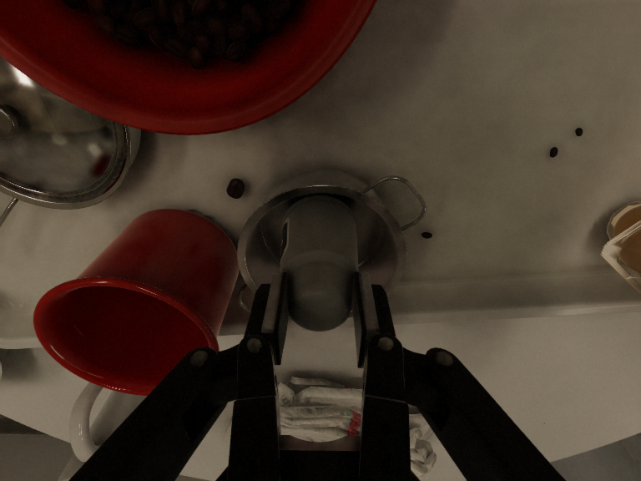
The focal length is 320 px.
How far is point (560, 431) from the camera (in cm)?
38.6
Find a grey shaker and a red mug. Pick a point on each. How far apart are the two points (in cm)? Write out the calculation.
Grey shaker: at (317, 223), depth ≈ 16.5 cm
Red mug: at (166, 266), depth ≈ 16.6 cm
Gap across the image ≈ 8.1 cm
Depth gap = 16.6 - 16.5 = 0.1 cm
Total distance = √(gap across the image² + depth gap²) = √(8.1² + 0.1²) = 8.1 cm
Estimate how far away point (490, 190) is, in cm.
20.7
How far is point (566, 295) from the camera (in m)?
0.232
